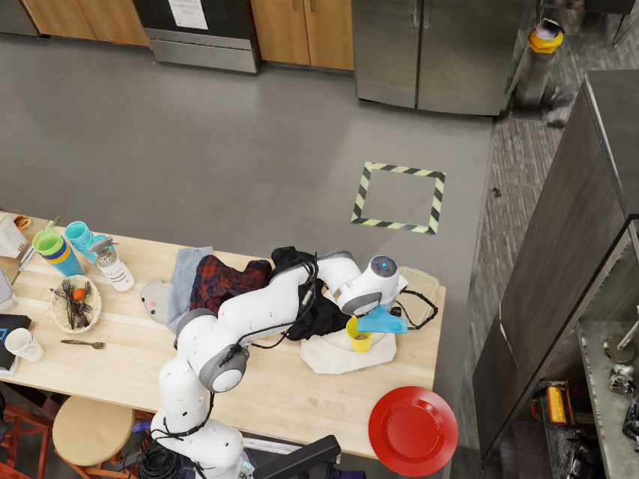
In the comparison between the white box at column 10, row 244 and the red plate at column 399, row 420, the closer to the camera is the red plate.
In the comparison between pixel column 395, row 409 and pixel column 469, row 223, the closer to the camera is pixel column 395, row 409.
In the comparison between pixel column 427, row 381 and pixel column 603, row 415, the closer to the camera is pixel column 603, row 415.
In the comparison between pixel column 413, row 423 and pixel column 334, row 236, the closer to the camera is pixel column 413, row 423.
